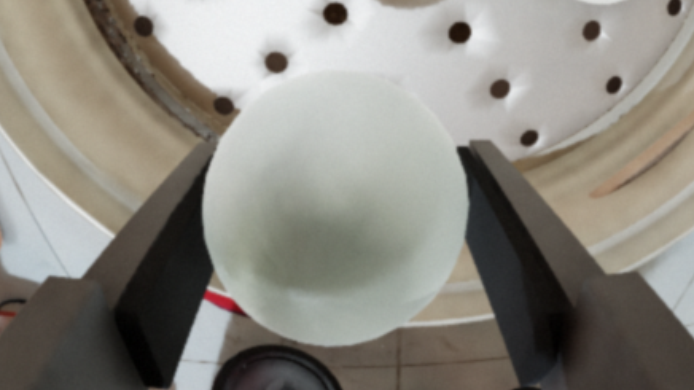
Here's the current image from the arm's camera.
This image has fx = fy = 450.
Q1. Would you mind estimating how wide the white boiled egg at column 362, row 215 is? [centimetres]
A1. 3.5 centimetres, roughly.

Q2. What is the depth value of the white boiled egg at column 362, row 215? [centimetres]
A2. 4.7 centimetres.

